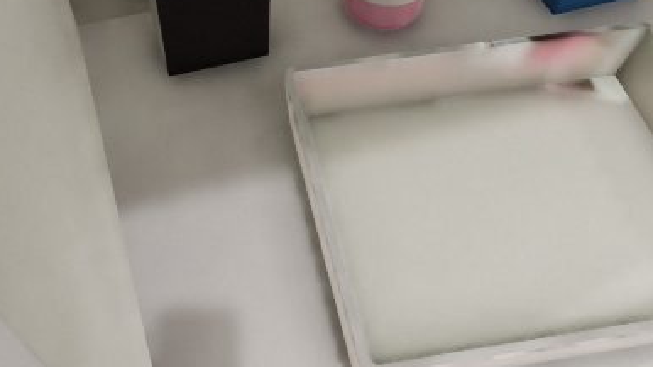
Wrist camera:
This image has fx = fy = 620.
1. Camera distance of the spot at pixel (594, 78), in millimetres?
396 mm
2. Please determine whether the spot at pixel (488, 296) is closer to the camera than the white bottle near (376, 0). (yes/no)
Yes
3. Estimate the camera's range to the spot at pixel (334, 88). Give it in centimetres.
34.9 cm
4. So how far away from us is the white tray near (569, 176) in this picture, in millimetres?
352 mm
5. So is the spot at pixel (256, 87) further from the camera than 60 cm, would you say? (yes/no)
No
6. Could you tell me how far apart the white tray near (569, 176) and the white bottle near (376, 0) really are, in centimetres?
15.1 cm
